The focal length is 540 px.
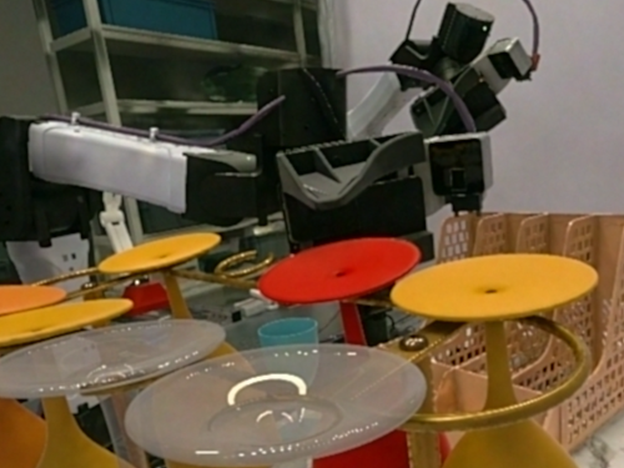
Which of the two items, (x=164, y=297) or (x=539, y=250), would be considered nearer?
(x=539, y=250)

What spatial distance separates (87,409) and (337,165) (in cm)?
44.6

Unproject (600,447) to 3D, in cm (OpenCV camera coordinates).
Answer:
(37.3, 27.5, 63.1)

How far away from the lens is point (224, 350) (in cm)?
37.6

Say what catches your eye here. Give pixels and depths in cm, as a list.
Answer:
- clear wine glass [267, 423]: 11.2 cm
- yellow wine glass [147, 261]: 35.7 cm

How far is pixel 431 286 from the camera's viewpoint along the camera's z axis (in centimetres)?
20.9

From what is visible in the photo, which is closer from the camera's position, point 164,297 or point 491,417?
point 491,417

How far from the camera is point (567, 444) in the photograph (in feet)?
2.03

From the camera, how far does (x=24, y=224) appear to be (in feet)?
1.88

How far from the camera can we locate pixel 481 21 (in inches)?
29.11

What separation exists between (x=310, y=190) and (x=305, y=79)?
5.96 inches

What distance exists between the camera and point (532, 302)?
168mm

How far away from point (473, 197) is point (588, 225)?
505 millimetres

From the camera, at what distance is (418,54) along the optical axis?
828 millimetres

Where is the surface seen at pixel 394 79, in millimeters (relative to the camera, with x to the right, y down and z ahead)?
(138, -245, 884)

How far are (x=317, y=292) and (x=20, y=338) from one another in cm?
10.9

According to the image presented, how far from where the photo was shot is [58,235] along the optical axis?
662 millimetres
